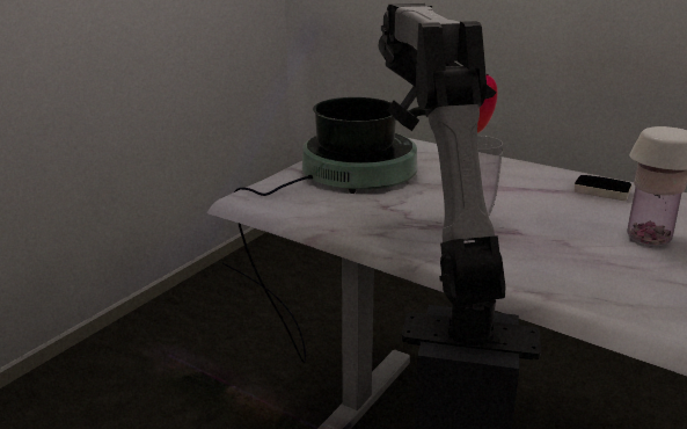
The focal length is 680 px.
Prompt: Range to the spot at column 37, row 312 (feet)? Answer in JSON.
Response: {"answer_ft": 6.8}

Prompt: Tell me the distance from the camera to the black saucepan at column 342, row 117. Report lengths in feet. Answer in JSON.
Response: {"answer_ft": 5.6}

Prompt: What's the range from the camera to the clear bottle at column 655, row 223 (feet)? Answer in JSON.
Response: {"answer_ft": 4.1}

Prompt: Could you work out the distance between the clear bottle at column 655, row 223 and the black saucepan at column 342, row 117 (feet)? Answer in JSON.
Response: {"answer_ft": 2.5}

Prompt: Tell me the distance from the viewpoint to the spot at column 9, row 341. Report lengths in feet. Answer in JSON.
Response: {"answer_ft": 6.6}

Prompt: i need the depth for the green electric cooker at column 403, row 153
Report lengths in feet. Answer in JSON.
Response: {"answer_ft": 5.1}

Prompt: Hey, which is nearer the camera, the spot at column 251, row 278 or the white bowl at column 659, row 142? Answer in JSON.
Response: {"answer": "white bowl at column 659, row 142"}

